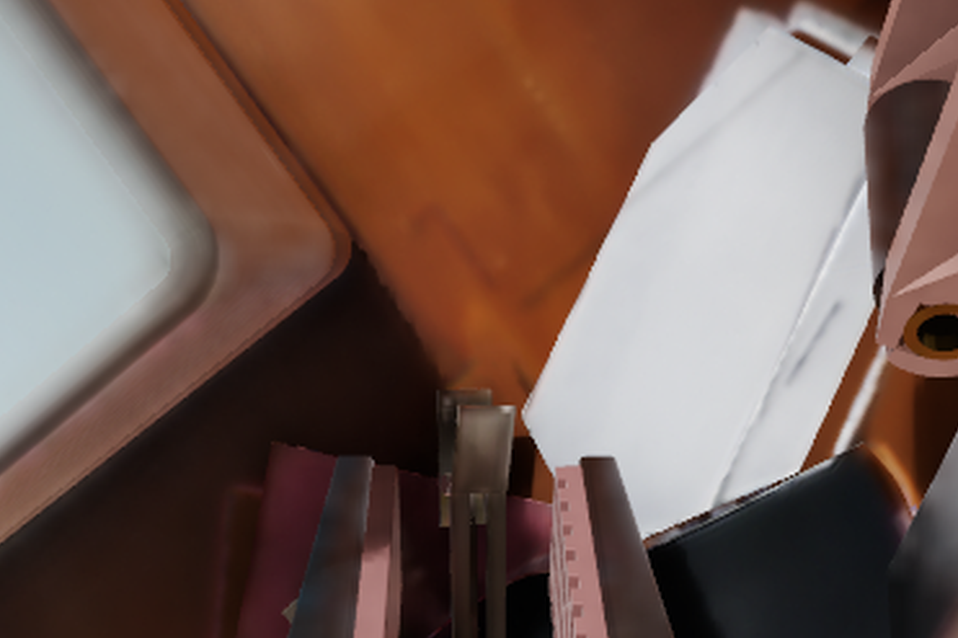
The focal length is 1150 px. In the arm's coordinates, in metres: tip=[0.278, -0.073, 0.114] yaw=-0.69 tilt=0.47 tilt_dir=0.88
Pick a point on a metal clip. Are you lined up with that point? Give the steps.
Metal clip: at (481, 427)
Going straight down, the gripper lands at: (472, 494)
Offset right in the picture ≈ 0.000 m
Offset up in the picture ≈ 0.011 m
Picture right, in the arm's axes = (cos(yaw), sin(yaw)) = (cos(-0.69), sin(-0.69)) = (0.771, -0.637)
Picture up, in the arm's axes = (-sin(yaw), cos(yaw)) = (0.637, 0.771)
Move = offset right × picture right + offset up × picture up = 0.000 × (0.771, -0.637) + 0.011 × (0.637, 0.771) = (0.007, 0.008) m
New position = tip + move = (0.278, -0.073) + (0.007, 0.008) = (0.285, -0.065) m
Distance to move = √(0.007² + 0.008²) = 0.011 m
Lined up (within 0.02 m)? 0.011 < 0.02, so yes
